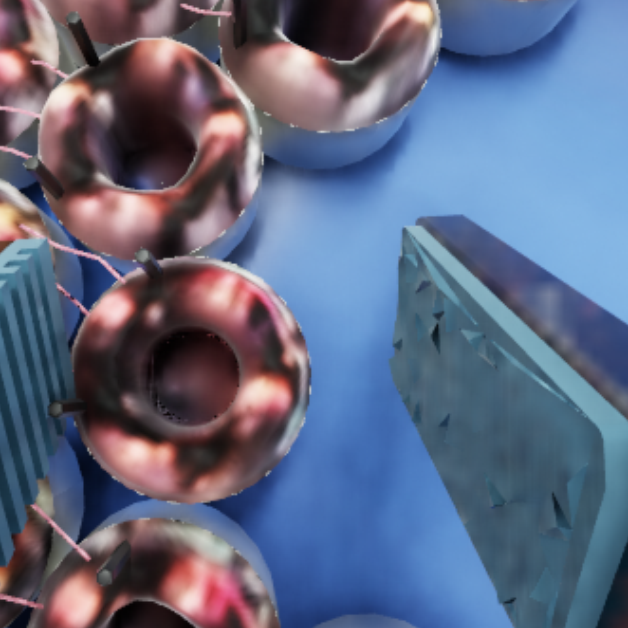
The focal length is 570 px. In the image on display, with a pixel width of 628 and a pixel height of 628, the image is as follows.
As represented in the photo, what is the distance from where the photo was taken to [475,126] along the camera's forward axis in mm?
114

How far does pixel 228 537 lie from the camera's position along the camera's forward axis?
0.277ft

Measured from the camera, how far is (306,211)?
0.353 feet

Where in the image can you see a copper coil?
[215,395]

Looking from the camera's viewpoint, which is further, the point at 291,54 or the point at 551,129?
the point at 551,129

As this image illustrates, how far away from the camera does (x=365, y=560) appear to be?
101 mm

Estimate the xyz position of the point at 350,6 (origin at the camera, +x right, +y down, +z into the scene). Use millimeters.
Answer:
(5, -52, 96)

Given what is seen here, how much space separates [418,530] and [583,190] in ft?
0.23

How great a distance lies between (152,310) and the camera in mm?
77

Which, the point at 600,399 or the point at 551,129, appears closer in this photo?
the point at 600,399

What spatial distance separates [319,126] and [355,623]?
3.03 inches

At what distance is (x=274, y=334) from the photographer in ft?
0.26

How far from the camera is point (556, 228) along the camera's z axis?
0.11 m

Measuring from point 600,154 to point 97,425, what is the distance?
0.10 m

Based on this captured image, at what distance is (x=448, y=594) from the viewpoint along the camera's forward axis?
102mm

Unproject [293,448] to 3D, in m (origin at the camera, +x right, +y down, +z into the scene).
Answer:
(-0.004, 0.023, 0.102)

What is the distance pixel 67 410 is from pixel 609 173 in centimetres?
10.4

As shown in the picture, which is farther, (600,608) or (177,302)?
(177,302)
